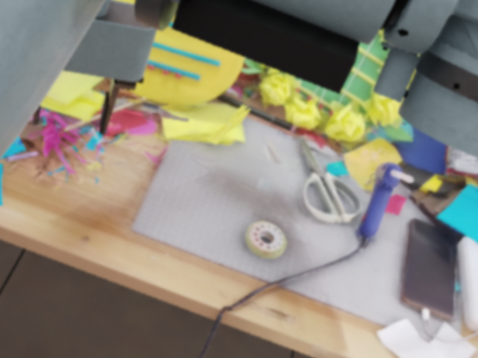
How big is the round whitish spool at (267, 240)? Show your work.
Real size ≈ 5.5 cm
Edge pixels: (246, 230), (283, 248)
Size in pixels = √((283 − 246)² + (248 − 230)²) = 41 px
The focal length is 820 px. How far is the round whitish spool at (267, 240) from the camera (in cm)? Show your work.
Depth = focal length × real size / size in pixels = 820 × 5.5 / 41 = 110.0 cm
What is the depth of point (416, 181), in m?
1.242
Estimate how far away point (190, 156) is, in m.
1.160
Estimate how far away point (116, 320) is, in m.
1.828
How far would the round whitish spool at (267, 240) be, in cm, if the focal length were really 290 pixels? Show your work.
Depth = focal length × real size / size in pixels = 290 × 5.5 / 41 = 38.9 cm
